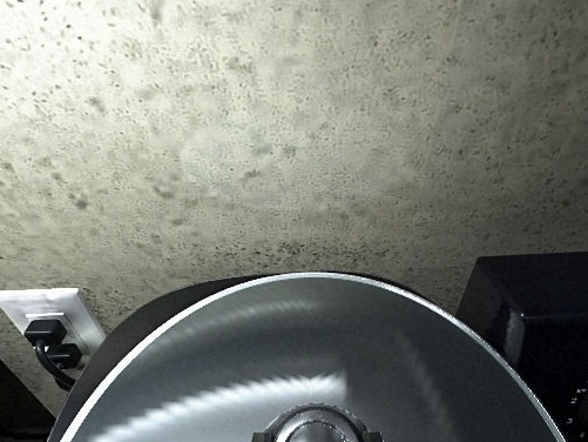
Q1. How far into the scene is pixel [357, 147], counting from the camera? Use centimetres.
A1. 25.7 centimetres

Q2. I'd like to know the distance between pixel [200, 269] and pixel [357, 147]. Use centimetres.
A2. 17.2 centimetres

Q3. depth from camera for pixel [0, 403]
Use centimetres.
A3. 29.9 centimetres

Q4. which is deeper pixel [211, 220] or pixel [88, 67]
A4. Pixel [211, 220]

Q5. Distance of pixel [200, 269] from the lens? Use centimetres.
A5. 33.2 centimetres

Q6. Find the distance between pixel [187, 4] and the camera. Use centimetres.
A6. 20.1 centimetres

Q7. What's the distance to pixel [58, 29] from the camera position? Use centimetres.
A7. 20.9 centimetres

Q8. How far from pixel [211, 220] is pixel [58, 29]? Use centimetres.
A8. 15.0 centimetres

